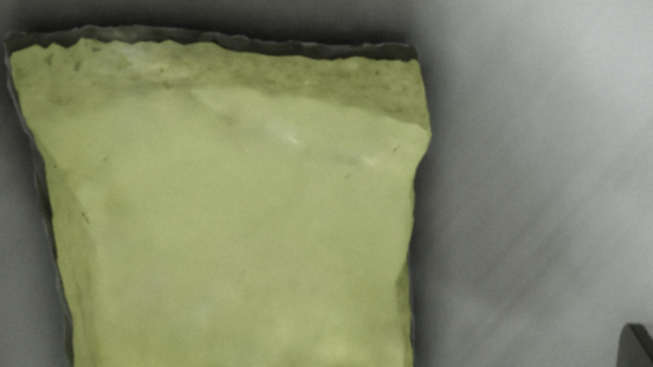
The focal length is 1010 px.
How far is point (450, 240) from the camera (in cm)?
15.5
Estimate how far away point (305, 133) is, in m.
0.127
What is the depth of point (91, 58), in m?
0.131
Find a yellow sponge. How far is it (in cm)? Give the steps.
Pixel: (176, 250)
Edges: (47, 236), (410, 236)
Span in the image = 410 − 47 = 363 px
True span ≈ 5.2 cm
Depth = focal length × true span ÷ span in the image = 1010 × 5.2 ÷ 363 = 14.5 cm
